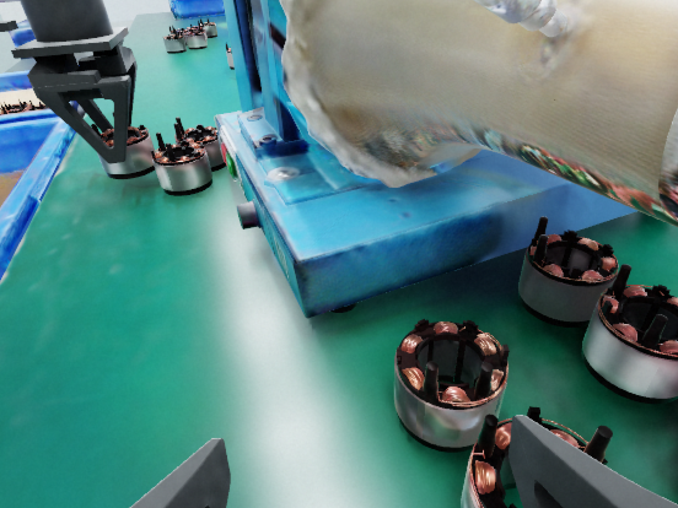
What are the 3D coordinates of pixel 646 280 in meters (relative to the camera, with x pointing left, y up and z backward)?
(-0.202, -0.017, -0.272)

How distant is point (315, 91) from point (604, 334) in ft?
0.617

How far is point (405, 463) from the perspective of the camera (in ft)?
0.611

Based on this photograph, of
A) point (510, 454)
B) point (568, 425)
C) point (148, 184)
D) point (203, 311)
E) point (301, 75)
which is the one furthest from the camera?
point (148, 184)

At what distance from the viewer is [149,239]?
0.353 metres

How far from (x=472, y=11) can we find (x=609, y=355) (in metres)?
0.166

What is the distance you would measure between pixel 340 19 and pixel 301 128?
8.3 cm

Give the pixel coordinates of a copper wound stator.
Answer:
[192,167]

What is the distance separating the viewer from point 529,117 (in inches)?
5.99

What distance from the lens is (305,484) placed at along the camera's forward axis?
18.2 centimetres

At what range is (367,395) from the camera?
0.708 ft

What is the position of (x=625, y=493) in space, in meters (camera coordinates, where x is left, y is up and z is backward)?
(-0.046, -0.038, -0.067)

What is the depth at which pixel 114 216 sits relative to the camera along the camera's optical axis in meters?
0.389

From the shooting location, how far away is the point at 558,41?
0.136 m

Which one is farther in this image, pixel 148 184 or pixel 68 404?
pixel 148 184

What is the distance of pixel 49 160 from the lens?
493 millimetres

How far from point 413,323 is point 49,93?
1.067 ft

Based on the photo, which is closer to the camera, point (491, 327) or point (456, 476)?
point (456, 476)
